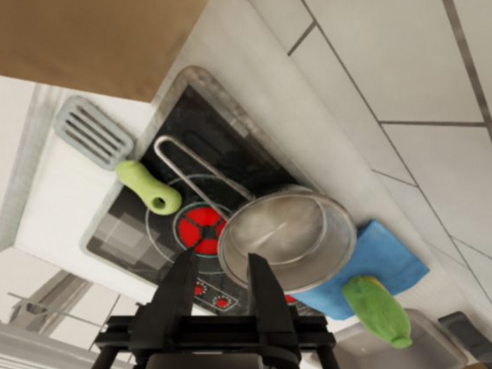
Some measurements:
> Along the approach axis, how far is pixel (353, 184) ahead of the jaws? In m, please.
0.040 m
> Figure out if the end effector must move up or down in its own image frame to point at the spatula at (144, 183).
Up
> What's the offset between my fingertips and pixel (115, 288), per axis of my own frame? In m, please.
Left by 0.130 m; down by 0.088 m; forward by 0.040 m
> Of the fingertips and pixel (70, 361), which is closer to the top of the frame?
The fingertips
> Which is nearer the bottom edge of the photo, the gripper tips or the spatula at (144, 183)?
The gripper tips
